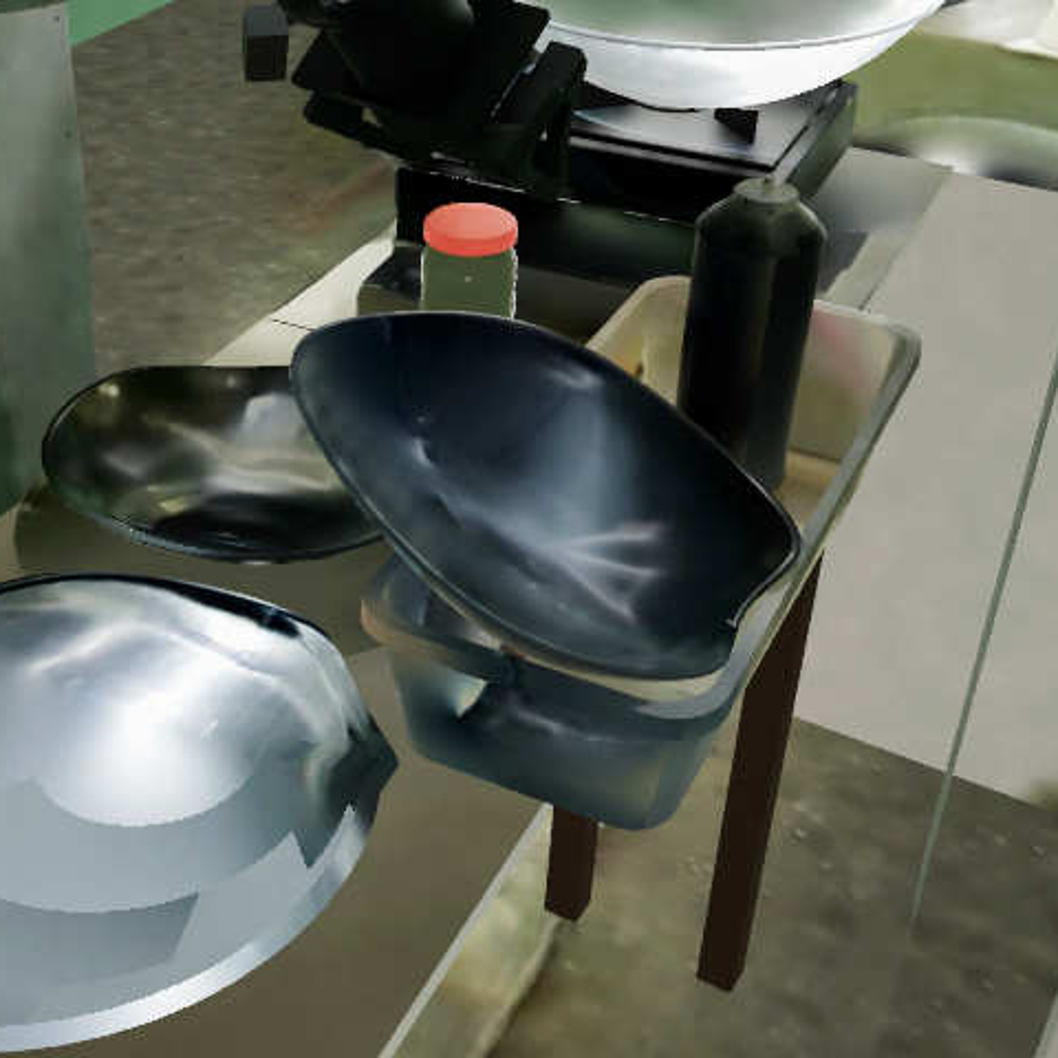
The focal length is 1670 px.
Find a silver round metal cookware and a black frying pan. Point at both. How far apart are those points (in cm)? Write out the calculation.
Silver round metal cookware: at (120, 730), depth ≈ 76.5 cm
Black frying pan: at (466, 479), depth ≈ 78.9 cm
Offset in the image plane ≈ 19.7 cm
Depth offset = 78.9 − 76.5 = 2.4 cm
Distance = √(offset in the image plane² + depth offset²) = √(19.7² + 2.4²) = 19.8 cm
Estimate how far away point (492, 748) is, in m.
0.726
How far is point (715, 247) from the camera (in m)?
0.859
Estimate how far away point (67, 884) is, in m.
0.687
